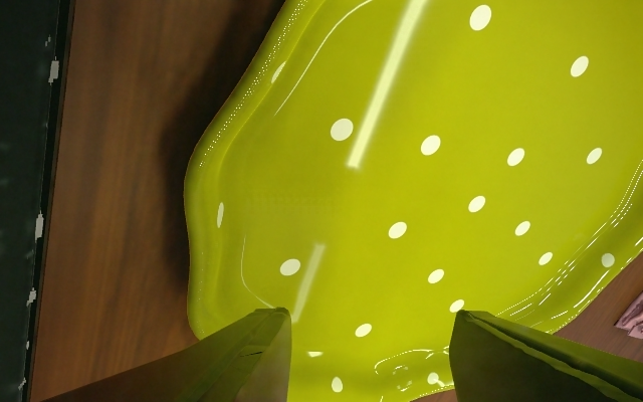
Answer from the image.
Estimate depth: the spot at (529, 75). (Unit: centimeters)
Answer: around 16.6 cm
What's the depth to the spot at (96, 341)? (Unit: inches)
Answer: around 6.6 in
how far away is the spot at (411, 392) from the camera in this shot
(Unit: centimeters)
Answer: around 22.3 cm
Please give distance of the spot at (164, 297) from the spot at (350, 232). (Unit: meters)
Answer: around 0.062 m
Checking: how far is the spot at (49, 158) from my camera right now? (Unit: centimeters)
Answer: around 14.4 cm
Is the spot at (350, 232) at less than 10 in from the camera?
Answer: yes
